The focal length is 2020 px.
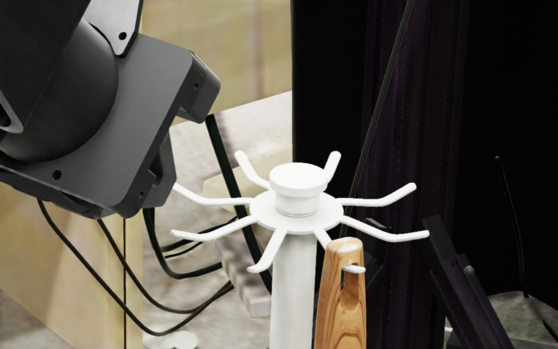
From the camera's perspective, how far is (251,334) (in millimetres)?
2720

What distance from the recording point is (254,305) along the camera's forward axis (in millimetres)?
2741

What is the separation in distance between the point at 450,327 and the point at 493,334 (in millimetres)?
482

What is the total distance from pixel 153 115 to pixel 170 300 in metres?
2.075

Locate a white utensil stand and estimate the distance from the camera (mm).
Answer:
[298, 192], 851 mm

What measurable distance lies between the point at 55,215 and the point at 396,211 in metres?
0.538

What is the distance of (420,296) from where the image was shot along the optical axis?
2.344m

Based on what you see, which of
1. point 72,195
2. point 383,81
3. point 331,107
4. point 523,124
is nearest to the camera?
point 72,195

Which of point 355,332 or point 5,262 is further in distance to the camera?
point 5,262

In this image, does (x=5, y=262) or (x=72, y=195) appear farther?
(x=5, y=262)

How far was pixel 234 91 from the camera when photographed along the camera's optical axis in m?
2.622

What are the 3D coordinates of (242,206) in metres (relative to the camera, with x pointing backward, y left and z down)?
(-2.659, 0.049, 0.042)

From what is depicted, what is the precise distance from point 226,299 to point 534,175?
459 mm

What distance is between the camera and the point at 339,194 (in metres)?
2.566

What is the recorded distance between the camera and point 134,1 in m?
0.750

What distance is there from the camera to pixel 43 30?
26.69 inches

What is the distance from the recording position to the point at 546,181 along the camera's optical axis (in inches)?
107.68

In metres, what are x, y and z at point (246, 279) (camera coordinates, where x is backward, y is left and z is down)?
(-2.791, 0.046, 0.145)
